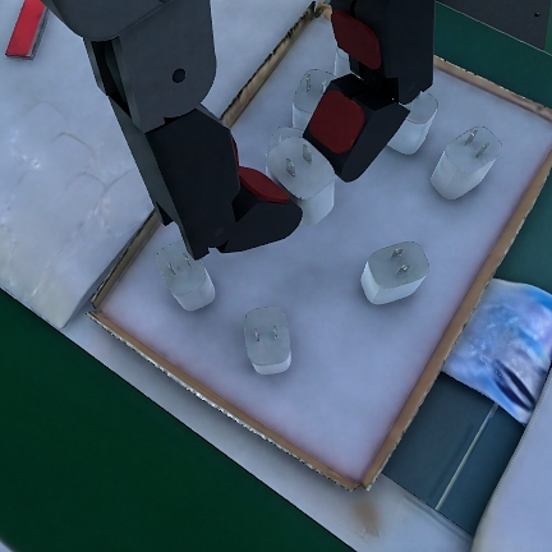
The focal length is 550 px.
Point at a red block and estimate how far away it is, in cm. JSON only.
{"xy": [22, 41], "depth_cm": 52.0}
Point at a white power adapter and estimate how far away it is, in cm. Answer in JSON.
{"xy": [261, 350], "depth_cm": 37.4}
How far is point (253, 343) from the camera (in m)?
0.376
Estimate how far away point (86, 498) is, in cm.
42.1
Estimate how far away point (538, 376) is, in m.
0.410
